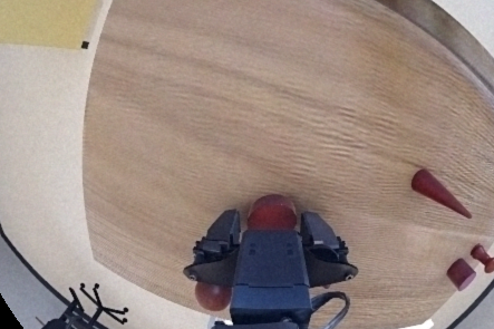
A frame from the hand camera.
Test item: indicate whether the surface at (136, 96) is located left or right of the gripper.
Left.
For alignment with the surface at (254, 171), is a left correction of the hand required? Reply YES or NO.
YES.
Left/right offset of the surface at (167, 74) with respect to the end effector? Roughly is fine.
Left: 3 inches.
